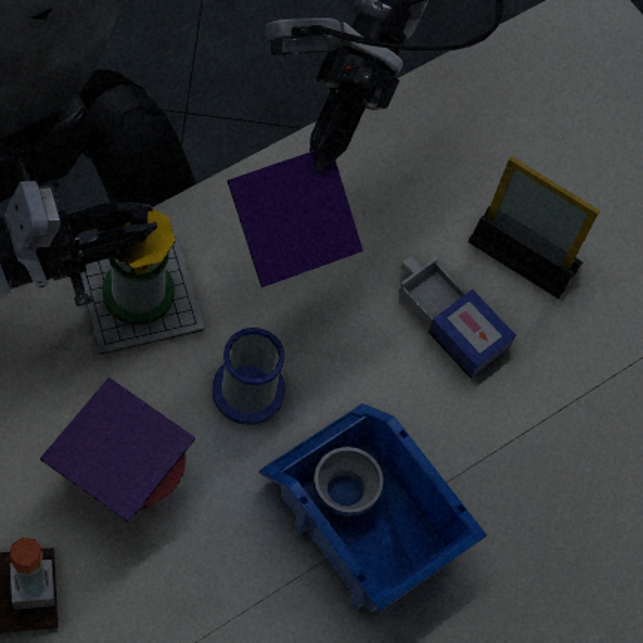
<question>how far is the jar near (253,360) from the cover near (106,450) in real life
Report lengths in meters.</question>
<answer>Around 0.19 meters</answer>
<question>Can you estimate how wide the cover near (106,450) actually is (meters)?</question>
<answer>Around 0.10 meters</answer>
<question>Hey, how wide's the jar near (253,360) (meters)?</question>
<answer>Around 0.07 meters</answer>
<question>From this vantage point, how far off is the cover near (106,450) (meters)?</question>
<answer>Around 1.43 meters</answer>
